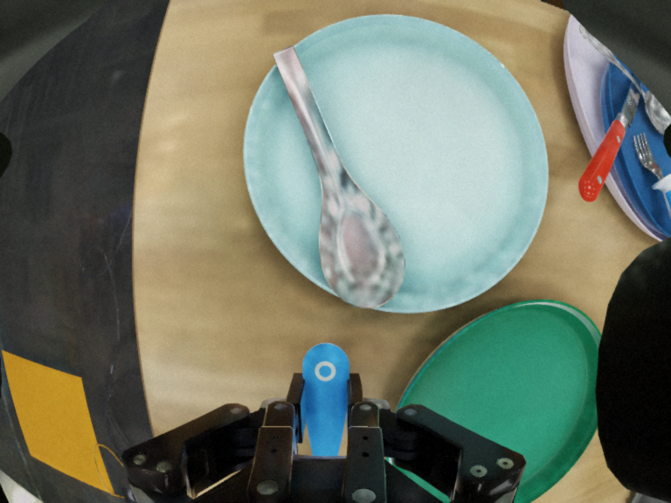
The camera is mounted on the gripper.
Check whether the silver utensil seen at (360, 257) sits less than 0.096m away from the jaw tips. Yes
